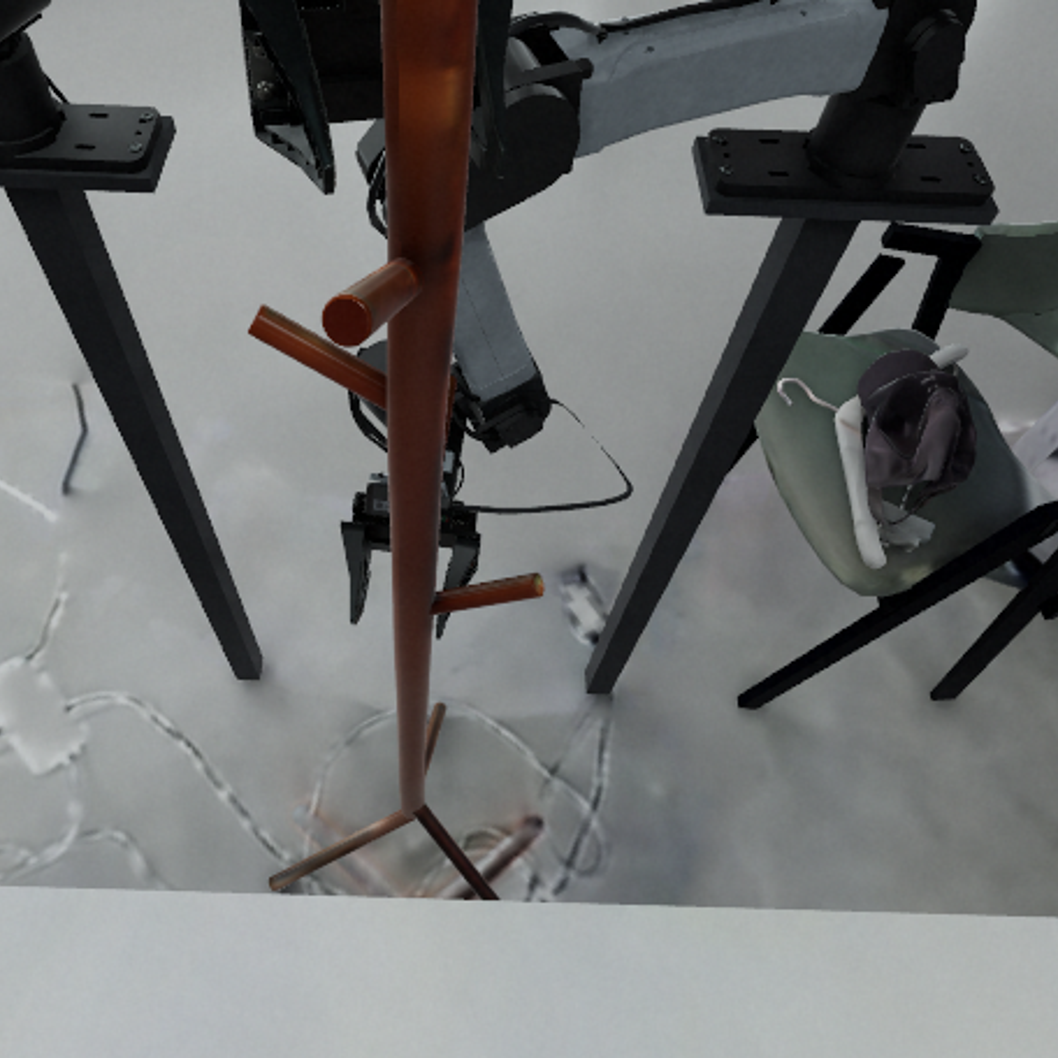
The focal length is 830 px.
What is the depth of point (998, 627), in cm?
120.3
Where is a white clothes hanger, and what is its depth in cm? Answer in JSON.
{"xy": [852, 465], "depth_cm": 114.9}
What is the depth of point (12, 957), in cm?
57.4
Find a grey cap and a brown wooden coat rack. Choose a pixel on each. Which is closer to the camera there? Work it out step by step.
Grey cap: pixel (903, 409), depth ≈ 113.2 cm
Brown wooden coat rack: pixel (414, 407), depth ≈ 43.1 cm
Depths: 43.1 < 113.2
Closer: brown wooden coat rack
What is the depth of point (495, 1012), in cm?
56.0
